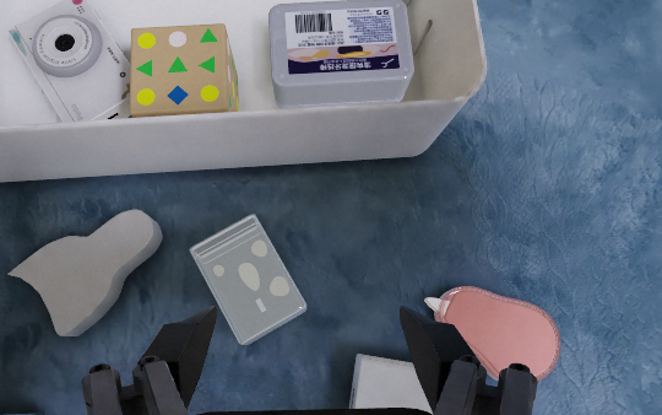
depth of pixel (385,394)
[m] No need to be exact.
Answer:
0.25
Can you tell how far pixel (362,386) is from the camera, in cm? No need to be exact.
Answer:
25
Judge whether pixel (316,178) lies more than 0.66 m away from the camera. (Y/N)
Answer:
N.
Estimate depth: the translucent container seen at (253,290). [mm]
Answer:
265
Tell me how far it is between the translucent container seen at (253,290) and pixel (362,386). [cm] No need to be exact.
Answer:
8
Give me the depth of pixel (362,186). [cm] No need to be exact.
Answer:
32
